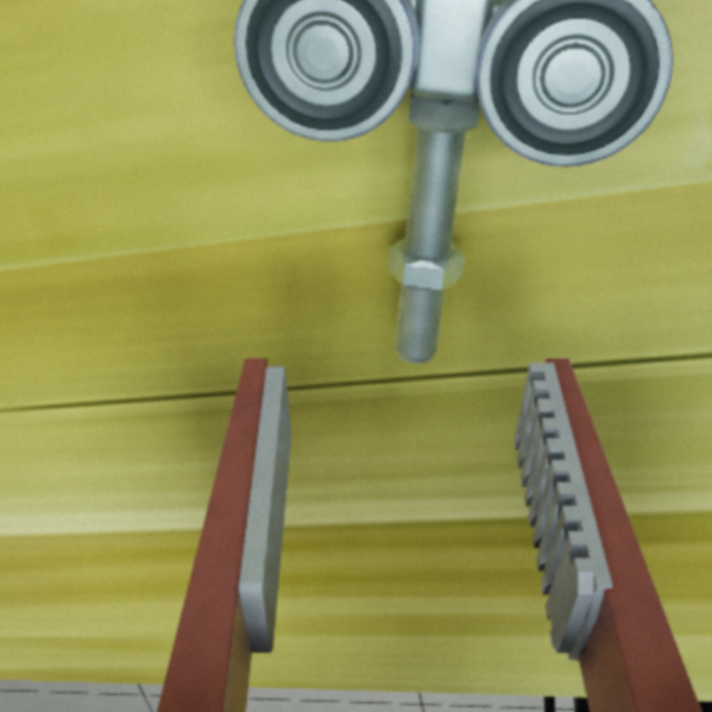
The silver pulley at (553, 68) from the spot at (301, 93), distance? Answer in centimetres. Answer in a sentence.
Answer: Going straight from the silver pulley at (553, 68) to the spot at (301, 93) covers 4.7 centimetres.
Give me the range from the camera to the silver pulley at (553, 68). Answer in centimetres. Answer in a sentence.
Answer: The scene depth at the silver pulley at (553, 68) is 13.8 centimetres.
How far off is the spot at (635, 680) from whoever took this picture? Answer in centimetres. Answer in a sentence.
Answer: The spot at (635, 680) is at a depth of 9.1 centimetres.
